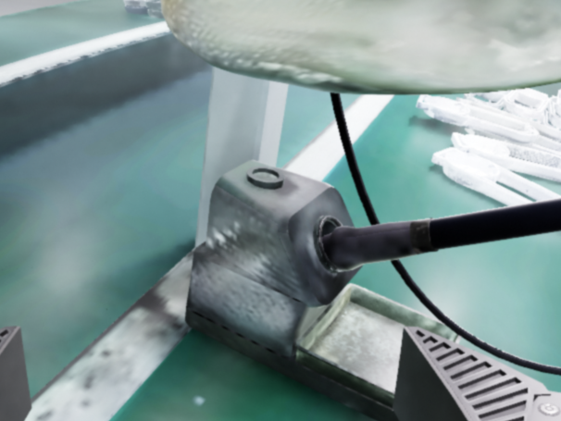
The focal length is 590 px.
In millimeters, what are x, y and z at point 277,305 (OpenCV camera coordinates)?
(-1, 50, 309)

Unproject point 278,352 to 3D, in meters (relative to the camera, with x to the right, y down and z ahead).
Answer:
(-0.001, 0.077, 0.317)

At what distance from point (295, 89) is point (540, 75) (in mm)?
722

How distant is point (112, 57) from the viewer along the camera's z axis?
88.0cm

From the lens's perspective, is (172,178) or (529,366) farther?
(172,178)

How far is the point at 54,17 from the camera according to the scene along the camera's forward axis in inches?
44.74

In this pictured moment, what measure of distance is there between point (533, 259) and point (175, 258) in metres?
0.31

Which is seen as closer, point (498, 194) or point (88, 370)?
point (88, 370)

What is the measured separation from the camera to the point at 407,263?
0.45m

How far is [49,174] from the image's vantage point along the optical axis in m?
0.50

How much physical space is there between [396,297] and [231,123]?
166 millimetres

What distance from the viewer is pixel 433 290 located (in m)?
0.42

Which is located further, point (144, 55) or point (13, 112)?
point (144, 55)

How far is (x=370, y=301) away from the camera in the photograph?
365mm

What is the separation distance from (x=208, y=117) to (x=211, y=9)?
217 mm

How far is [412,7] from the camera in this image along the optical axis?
0.451 feet

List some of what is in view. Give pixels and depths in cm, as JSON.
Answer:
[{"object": "black rod", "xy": [338, 249], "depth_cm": 30.7}]

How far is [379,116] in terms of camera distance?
0.78m
